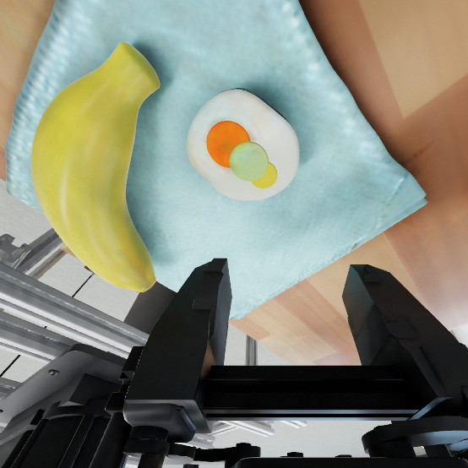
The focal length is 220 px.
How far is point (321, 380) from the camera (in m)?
0.06
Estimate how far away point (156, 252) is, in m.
0.12
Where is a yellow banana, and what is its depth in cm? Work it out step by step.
Location: (95, 166)
Edge pixels: (92, 270), (96, 68)
Size in pixels = √((96 − 92)² + (270 − 68)²) = 202 px
Real size ≈ 7.4 cm
Depth = focal length × real size ÷ size in pixels = 220 × 7.4 ÷ 202 = 8.1 cm
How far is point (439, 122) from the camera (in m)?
0.10
